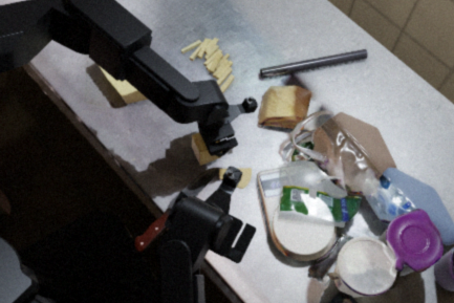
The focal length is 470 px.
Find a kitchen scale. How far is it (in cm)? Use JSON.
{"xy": [298, 234], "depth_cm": 104.6}
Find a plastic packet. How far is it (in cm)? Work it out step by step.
Location: (301, 193)
Endpoints: (280, 188), (361, 199)
Apparent span = √((361 - 280)² + (199 - 188)²) = 82 px
True span ≈ 19.2 cm
Depth = focal length × true span / apparent span = 470 × 19.2 / 82 = 110.0 cm
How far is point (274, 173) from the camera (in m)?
1.124
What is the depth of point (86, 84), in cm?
120.6
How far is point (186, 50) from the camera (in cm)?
126.6
